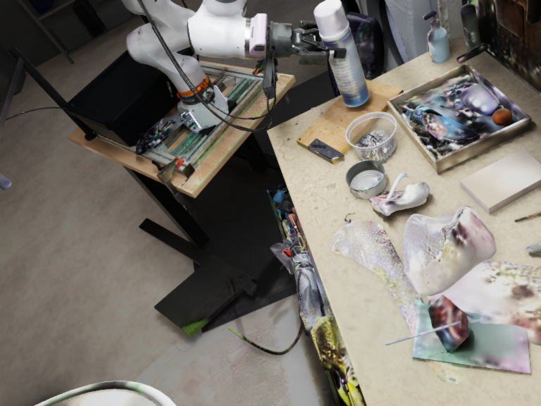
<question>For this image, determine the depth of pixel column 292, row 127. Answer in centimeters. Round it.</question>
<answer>That's 122 cm.</answer>
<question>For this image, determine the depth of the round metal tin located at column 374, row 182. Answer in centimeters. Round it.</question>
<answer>That's 98 cm.</answer>
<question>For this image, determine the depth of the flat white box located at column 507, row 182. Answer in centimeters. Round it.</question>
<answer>That's 84 cm.</answer>
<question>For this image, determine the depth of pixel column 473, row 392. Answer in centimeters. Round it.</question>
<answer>That's 66 cm.</answer>
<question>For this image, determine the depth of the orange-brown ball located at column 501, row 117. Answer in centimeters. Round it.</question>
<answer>That's 90 cm.</answer>
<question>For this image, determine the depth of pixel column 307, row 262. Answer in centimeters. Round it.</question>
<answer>That's 107 cm.</answer>
